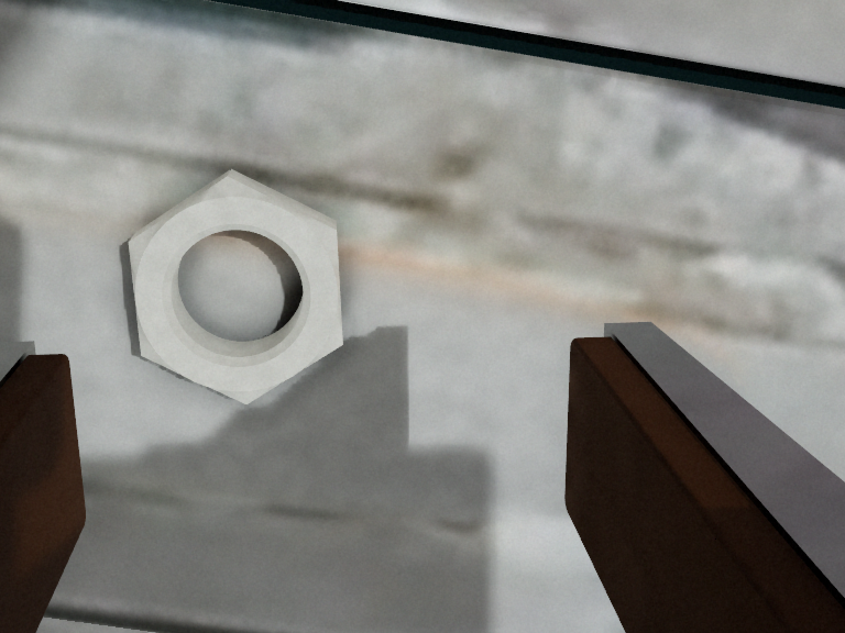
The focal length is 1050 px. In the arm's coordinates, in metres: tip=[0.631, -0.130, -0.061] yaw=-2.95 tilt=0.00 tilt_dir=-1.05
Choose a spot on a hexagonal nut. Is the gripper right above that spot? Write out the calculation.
Hexagonal nut: pixel (154, 262)
Spot straight below the gripper: (322, 303)
Gap right in the picture ≈ -0.019 m
Gap up in the picture ≈ 0.006 m
Picture right, in the arm's axes = (cos(yaw), sin(yaw)) = (cos(-2.95), sin(-2.95)) = (-0.982, -0.190)
Picture up, in the arm's axes = (-sin(yaw), cos(yaw)) = (0.190, -0.982)
Move = gap right × picture right + gap up × picture up = -0.019 × (-0.982, -0.190) + 0.006 × (0.190, -0.982) = (0.020, -0.002) m
Target = tip + move = (0.631, -0.130) + (0.020, -0.002) = (0.651, -0.132) m
Length of the move = √(0.020² + (-0.002)²) = 0.02010 m
Lined up (within 0.02 m)? 0.02010 ≥ 0.02, so no
